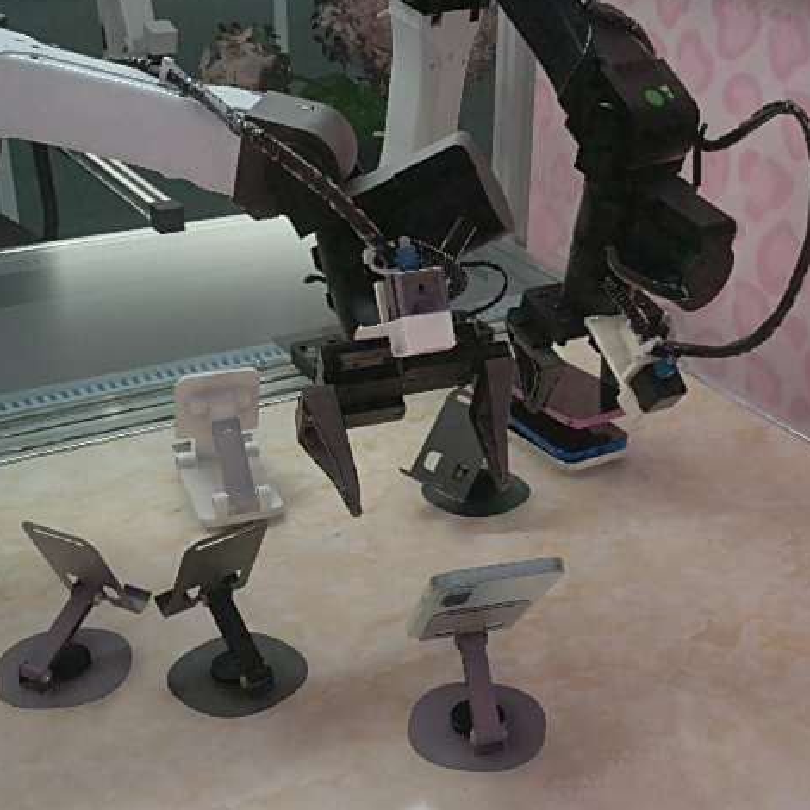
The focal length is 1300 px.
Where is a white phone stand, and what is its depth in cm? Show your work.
Pixel: (228, 488)
Edges: (208, 372), (236, 523)
Size in the image = sqrt((236 - 208)^2 + (523 - 372)^2) = 154 px
True size ≈ 11.8 cm
Distance from the camera = focal length * true size / size in the image = 1300 * 11.8 / 154 = 99.6 cm
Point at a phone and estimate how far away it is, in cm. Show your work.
Pixel: (543, 571)
Edges: (415, 606), (552, 585)
Size in the image = sqrt((552 - 415)^2 + (606 - 585)^2) = 139 px
True size ≈ 7.7 cm
Distance from the camera = focal length * true size / size in the image = 1300 * 7.7 / 139 = 72.0 cm
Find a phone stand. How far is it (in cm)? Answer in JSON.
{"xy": [199, 676], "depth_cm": 82.5}
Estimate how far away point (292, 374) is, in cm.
124.6
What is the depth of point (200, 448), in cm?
105.2
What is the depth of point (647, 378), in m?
0.98
